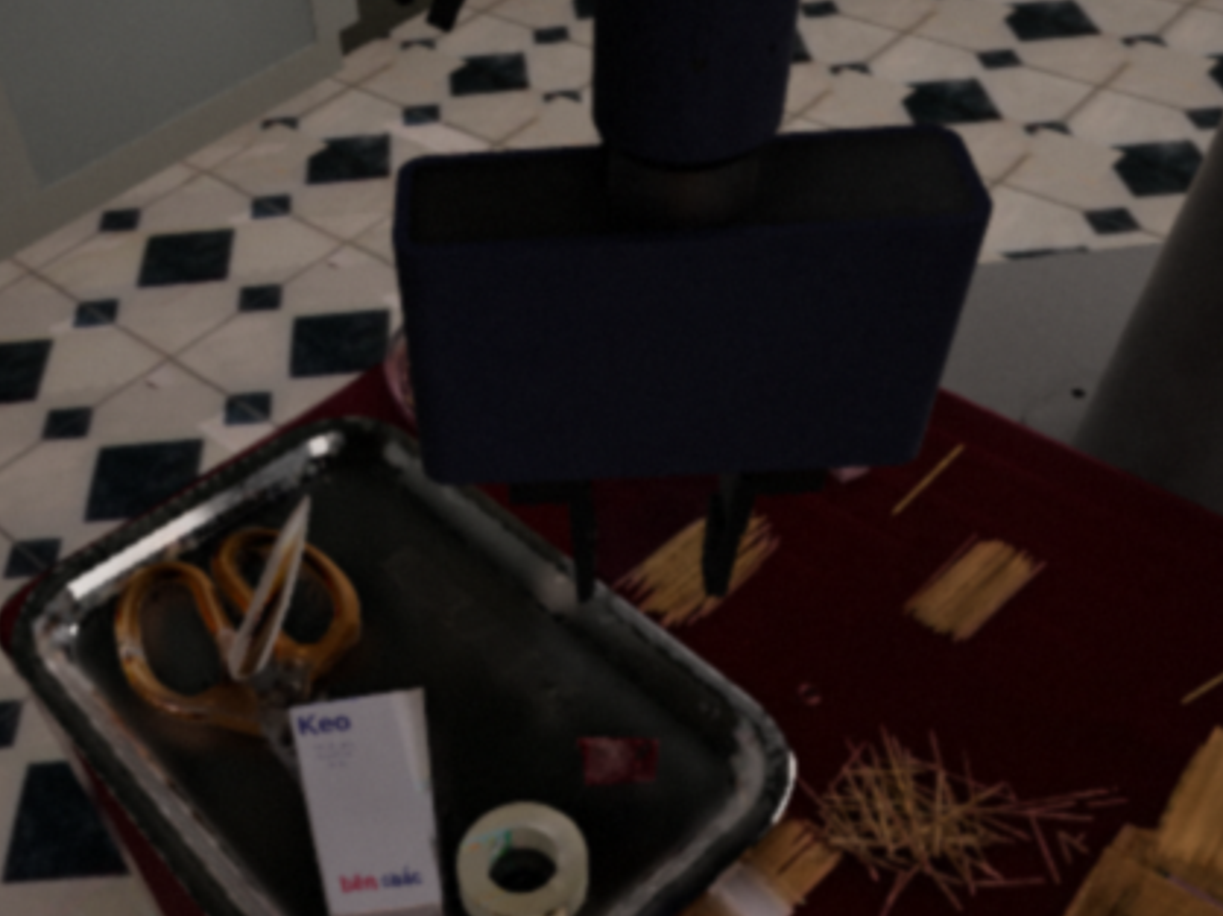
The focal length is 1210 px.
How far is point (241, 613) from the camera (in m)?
0.55
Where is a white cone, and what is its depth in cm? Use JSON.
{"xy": [256, 621], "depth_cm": 49.2}
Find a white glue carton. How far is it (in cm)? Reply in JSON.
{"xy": [396, 838], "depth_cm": 44.9}
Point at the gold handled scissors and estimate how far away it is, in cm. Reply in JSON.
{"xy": [235, 709], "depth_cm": 50.1}
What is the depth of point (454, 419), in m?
0.35
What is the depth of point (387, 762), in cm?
47.3
